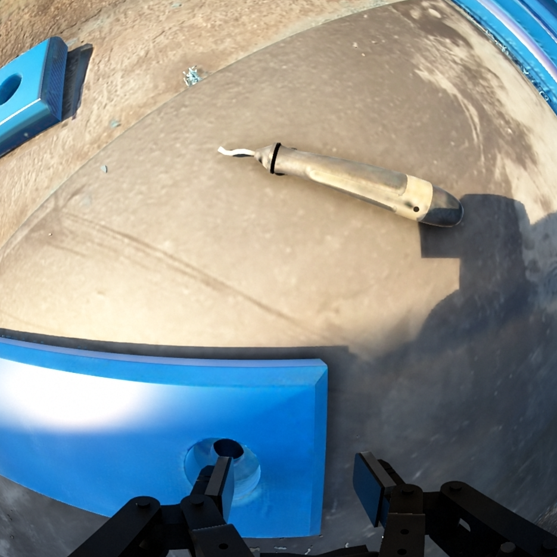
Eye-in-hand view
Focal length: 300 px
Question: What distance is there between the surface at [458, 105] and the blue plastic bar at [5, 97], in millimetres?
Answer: About 445 millimetres apart.

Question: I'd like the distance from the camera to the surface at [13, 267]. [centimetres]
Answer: Somewhere near 16.3 centimetres.

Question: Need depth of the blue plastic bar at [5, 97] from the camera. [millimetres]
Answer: About 185 millimetres from the camera.

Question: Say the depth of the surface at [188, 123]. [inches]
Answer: It's 7.0 inches away.

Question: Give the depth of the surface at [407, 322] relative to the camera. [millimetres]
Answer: About 170 millimetres from the camera.

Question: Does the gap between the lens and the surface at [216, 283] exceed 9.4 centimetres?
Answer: Yes

